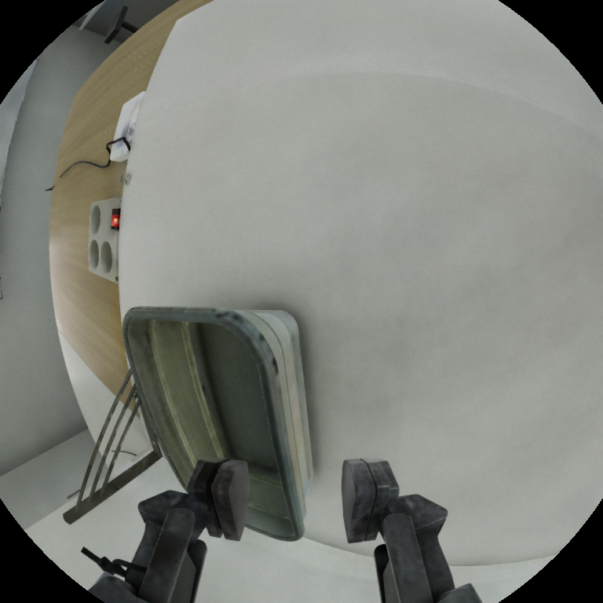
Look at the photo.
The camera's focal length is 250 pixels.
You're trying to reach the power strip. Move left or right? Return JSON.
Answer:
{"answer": "left"}
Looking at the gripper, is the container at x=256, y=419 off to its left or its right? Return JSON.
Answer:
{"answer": "left"}
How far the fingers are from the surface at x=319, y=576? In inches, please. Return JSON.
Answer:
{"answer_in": 8.8}
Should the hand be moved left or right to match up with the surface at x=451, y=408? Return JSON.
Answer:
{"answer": "right"}
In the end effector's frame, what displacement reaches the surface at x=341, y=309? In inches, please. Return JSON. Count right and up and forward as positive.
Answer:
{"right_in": 1.0, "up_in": 3.0, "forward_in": 1.5}
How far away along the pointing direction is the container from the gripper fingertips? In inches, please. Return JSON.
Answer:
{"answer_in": 3.0}
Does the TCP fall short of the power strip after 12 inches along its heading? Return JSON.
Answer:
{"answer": false}
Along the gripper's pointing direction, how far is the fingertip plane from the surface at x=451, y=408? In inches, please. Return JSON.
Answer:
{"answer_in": 0.9}
